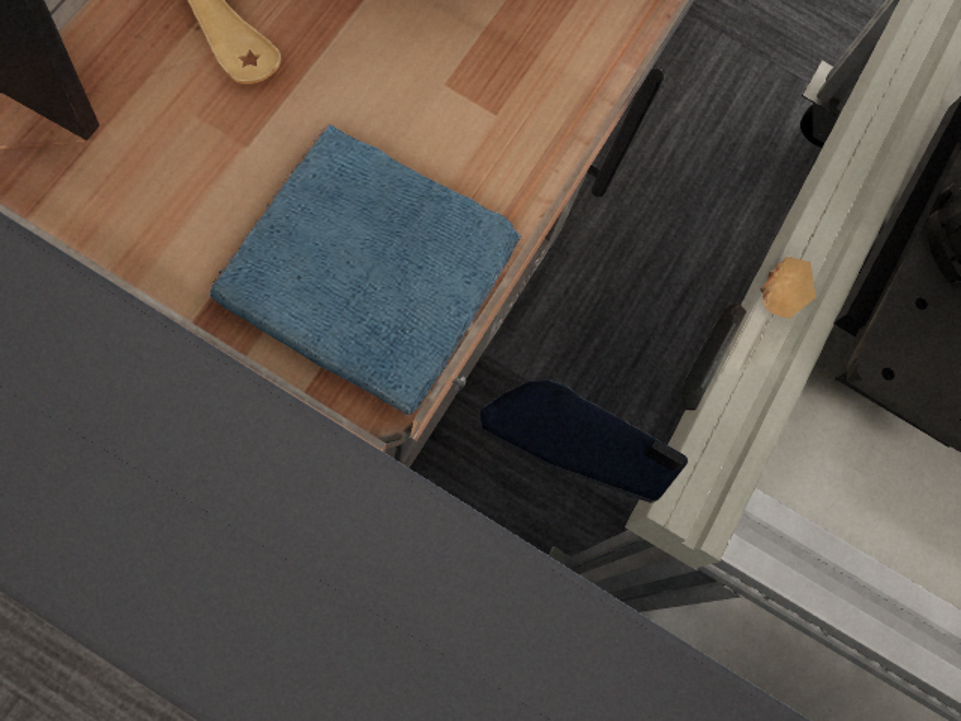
Query: the blue folded cloth located at [341, 263], width
Roughly is fine. Tell me briefly.
Result: About 11 cm, judging by the image.
